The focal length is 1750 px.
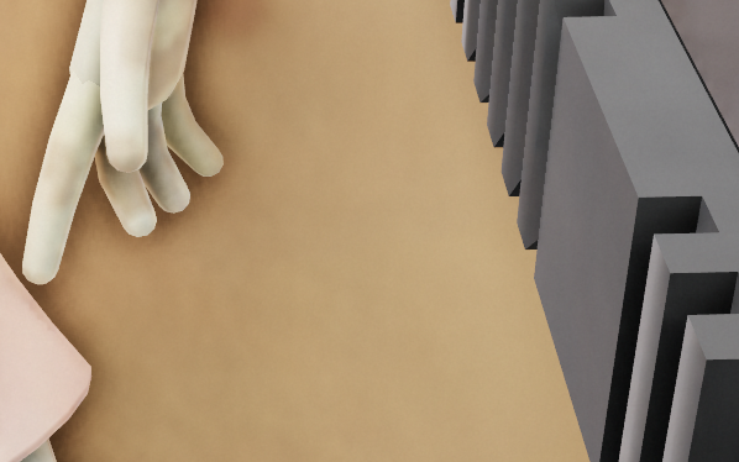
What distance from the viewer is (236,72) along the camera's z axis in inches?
5.47

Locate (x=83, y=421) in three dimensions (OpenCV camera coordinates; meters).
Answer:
(-0.024, 0.016, 0.144)

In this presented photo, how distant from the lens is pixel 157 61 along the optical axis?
0.127 meters

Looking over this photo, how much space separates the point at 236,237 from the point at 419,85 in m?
0.019

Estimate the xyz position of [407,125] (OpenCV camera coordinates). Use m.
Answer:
(0.003, -0.009, 0.142)

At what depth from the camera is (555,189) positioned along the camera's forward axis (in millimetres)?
68

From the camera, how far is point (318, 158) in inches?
5.56

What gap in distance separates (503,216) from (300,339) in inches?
0.76

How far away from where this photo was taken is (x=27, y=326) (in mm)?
128

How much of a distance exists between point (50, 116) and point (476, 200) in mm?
35

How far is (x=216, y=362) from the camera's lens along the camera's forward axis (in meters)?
0.144

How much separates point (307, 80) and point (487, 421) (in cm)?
3.3

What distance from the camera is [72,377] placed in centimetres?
12.9

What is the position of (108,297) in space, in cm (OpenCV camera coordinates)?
(-2.1, 0.5, 14.2)

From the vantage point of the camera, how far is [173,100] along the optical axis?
0.441ft

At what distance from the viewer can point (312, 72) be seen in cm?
14.0

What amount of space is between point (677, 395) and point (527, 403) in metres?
0.096
